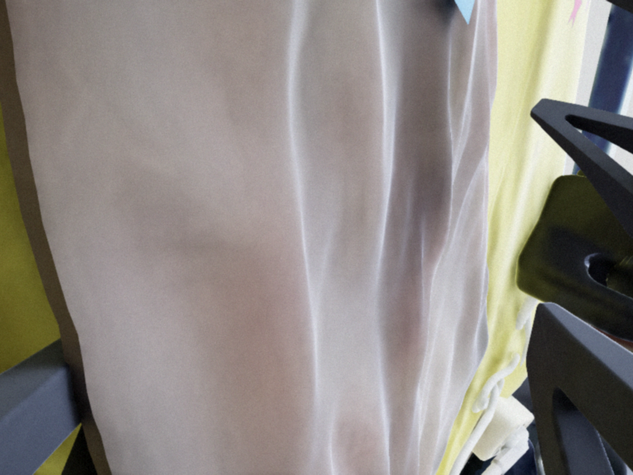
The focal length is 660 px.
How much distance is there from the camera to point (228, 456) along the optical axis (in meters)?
0.125

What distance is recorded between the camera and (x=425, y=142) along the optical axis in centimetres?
22.0

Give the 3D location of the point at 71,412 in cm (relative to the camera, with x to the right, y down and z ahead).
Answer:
(-3.2, 2.3, 8.7)

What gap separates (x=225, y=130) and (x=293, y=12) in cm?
2.6

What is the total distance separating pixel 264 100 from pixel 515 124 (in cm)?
33.1

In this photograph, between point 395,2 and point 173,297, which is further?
point 395,2

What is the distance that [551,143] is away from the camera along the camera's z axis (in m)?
0.518

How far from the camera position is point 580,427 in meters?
0.102

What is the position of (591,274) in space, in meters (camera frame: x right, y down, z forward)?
(0.225, 0.031, 0.535)

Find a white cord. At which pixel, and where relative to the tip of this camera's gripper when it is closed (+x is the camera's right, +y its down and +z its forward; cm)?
(478, 404), offset (12.4, 11.6, 40.1)

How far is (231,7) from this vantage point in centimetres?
9.5

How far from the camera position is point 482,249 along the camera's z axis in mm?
388

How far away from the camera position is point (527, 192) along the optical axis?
1.660 feet

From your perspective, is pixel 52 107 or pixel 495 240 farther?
pixel 495 240

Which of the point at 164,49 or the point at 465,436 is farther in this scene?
the point at 465,436

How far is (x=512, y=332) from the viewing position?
59.2 cm

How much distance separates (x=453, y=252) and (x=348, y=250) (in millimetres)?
166

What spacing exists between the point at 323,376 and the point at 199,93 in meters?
0.089
